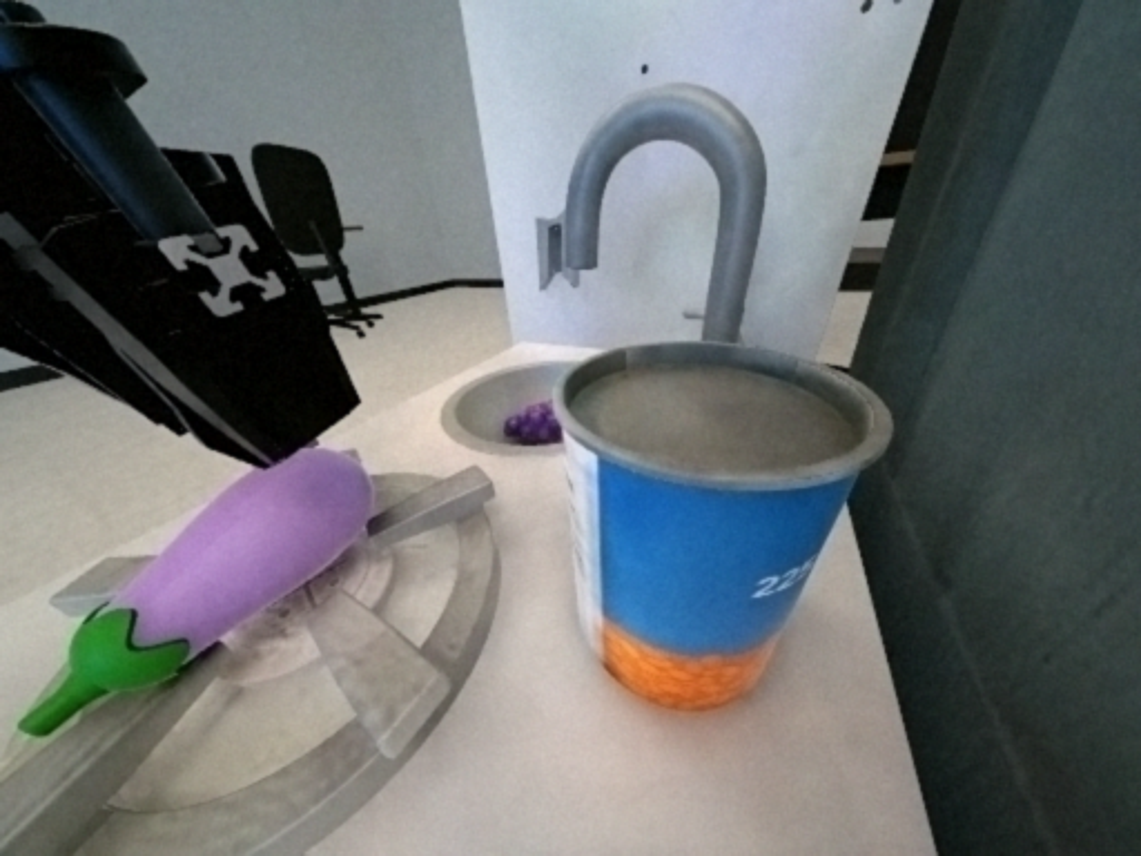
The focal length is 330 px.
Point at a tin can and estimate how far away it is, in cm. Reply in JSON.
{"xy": [669, 453], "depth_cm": 6.4}
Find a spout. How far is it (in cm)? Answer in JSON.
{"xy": [638, 110], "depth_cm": 14.6}
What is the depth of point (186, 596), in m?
0.079
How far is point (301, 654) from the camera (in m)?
0.098
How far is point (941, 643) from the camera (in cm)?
16.3
